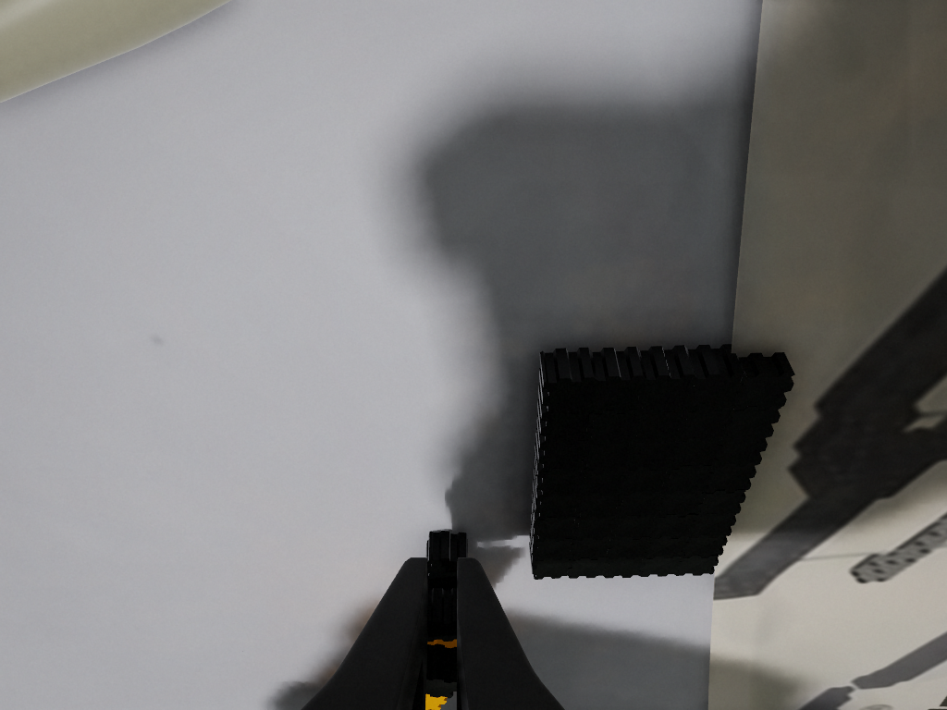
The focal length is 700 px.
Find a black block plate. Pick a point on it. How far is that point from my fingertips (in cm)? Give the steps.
Where the fingertips would meet: pixel (442, 587), depth ≈ 11.2 cm
Black block plate: pixel (670, 495), depth ≈ 10.7 cm
Ahead = object depth − fingertip depth = 10.7 − 11.2 = -0.5 cm
Right of the fingertips ≈ 3.5 cm
Down from the fingertips ≈ -1.6 cm
Distance = √(ahead² + right² + down²) = √((-0.5)² + 3.5² + (-1.6)²) = 3.9 cm
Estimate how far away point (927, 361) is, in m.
0.093
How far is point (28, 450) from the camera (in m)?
0.107
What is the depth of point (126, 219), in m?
0.079
